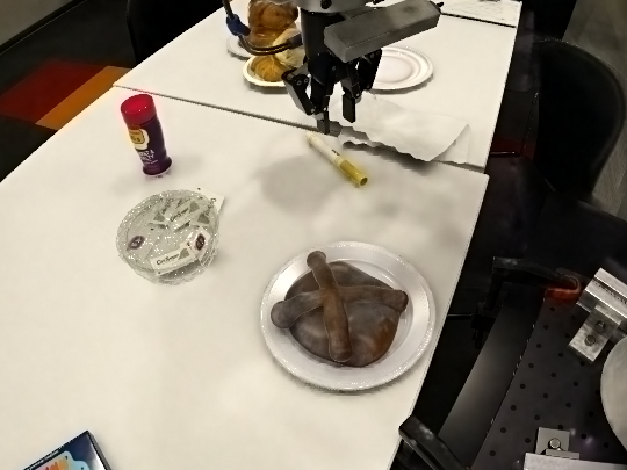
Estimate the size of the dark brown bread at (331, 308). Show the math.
True size ≈ 12.4 cm
Endpoints: (290, 287), (393, 340)
Size in the image = sqrt((393 - 290)^2 + (340 - 287)^2) = 116 px
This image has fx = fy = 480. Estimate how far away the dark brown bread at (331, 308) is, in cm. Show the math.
Depth = focal length * true size / size in the image = 480 * 12.4 / 116 = 51.3 cm
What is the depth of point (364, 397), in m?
0.43
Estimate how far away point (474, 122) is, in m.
0.77
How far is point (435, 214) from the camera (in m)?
0.62
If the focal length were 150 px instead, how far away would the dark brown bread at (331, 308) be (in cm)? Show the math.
Depth = focal length * true size / size in the image = 150 * 12.4 / 116 = 16.0 cm
